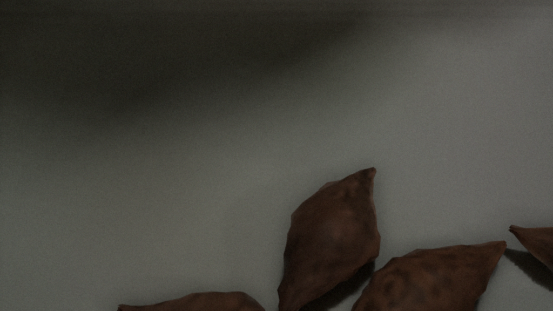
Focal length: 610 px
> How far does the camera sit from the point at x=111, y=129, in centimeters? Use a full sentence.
Looking through the camera, the point at x=111, y=129 is about 21.6 centimetres away.
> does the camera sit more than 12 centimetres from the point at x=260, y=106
yes
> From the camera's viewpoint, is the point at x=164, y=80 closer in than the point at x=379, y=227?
no
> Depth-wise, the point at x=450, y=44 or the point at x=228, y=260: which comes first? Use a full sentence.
Depth-wise, of the point at x=450, y=44 and the point at x=228, y=260, the nearer is the point at x=228, y=260.
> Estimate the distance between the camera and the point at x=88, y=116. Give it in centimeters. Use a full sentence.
The distance between the camera and the point at x=88, y=116 comes out to 22.1 centimetres.
